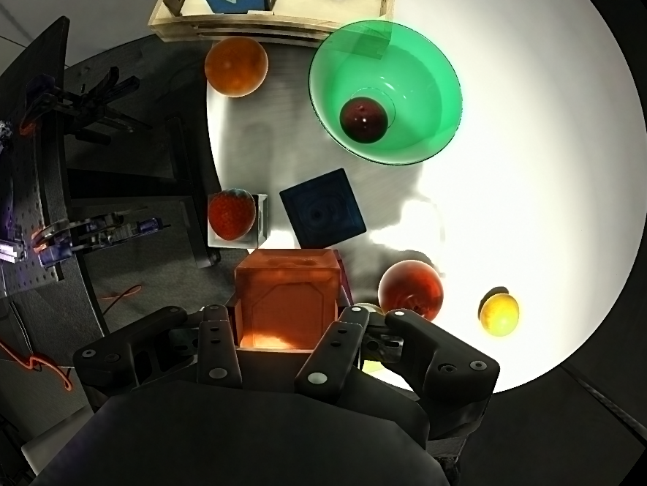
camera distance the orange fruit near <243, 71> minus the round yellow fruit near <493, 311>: -8 cm.
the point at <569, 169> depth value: 33 cm.
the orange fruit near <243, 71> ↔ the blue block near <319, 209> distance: 17 cm.
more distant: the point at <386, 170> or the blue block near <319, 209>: The point at <386, 170>.
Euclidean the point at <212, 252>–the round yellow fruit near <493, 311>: 96 cm.
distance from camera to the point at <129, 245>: 105 cm.
